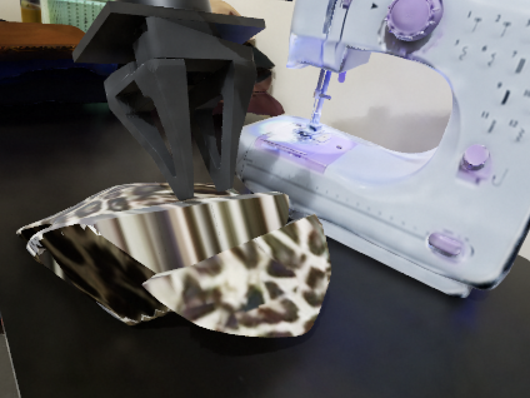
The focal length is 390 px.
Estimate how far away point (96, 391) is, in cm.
21.0
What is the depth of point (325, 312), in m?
0.293
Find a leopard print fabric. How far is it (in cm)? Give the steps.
Pixel: (210, 240)
Edge pixels: (25, 240), (331, 268)
Size in pixels = sqrt((331 - 25)^2 + (268 - 240)^2) = 307 px
Physical size ≈ 18.5 cm
Depth = focal length * physical size / size in pixels = 390 * 18.5 / 307 = 23.5 cm
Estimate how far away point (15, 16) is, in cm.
125.6
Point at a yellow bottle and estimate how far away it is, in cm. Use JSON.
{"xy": [30, 5], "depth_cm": 80.6}
